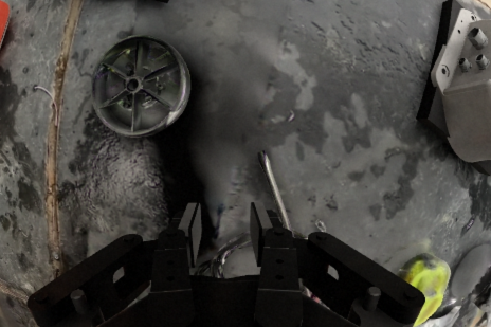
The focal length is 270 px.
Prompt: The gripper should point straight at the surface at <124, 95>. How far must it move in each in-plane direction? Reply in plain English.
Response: 4.2 inches to the left and 3.2 inches up to line up with the surface at <124, 95>.

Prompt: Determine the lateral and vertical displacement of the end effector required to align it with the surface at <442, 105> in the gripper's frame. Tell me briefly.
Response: Shift 10.5 inches to the right and 3.5 inches up.

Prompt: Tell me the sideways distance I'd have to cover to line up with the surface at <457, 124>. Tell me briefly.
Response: Roughly 11.0 inches to the right for the surface at <457, 124>.

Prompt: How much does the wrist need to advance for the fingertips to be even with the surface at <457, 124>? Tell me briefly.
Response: About 3.9 inches.

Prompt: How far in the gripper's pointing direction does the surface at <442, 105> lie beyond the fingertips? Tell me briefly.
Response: Around 4.6 inches to go.

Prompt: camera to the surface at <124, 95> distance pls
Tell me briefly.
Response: Maybe 10.1 inches.

